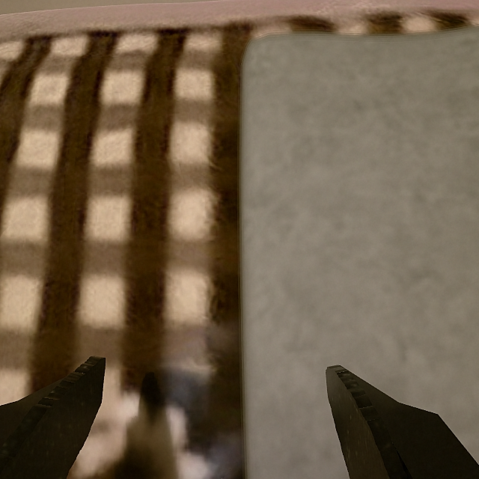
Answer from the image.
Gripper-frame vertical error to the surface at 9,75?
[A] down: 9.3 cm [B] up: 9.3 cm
B
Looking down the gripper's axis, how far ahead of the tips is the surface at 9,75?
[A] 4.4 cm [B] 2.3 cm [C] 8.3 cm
C
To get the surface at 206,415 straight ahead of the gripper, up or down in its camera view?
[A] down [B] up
A
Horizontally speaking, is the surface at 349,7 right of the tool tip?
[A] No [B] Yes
B
